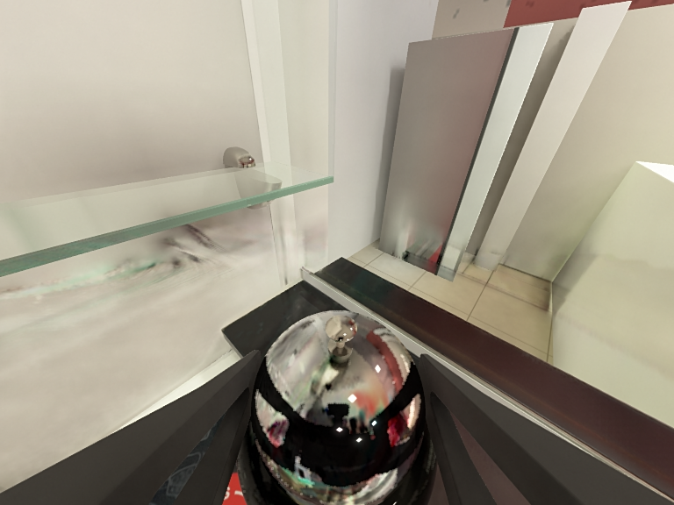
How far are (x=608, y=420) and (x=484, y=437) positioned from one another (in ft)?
1.090

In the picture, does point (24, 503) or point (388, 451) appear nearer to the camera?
point (24, 503)

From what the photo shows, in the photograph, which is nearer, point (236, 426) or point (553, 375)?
point (236, 426)

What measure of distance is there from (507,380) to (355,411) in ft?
0.988

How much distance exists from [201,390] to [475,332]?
0.363 metres

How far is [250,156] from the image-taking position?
241 mm

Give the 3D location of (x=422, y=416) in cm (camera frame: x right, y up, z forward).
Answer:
(3.1, -5.9, 8.3)

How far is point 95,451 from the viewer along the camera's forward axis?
0.046 metres

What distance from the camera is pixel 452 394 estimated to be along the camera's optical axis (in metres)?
0.075

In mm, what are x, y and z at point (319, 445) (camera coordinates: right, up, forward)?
(-5, -57, 68)

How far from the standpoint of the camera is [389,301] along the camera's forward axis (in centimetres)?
38.0

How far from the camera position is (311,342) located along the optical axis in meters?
0.088

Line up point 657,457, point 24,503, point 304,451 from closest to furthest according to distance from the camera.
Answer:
point 24,503
point 304,451
point 657,457

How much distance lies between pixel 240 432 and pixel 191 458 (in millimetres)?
250

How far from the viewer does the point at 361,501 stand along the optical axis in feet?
0.226

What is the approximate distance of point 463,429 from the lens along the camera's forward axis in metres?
0.231

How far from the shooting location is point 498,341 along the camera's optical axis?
32.0 cm
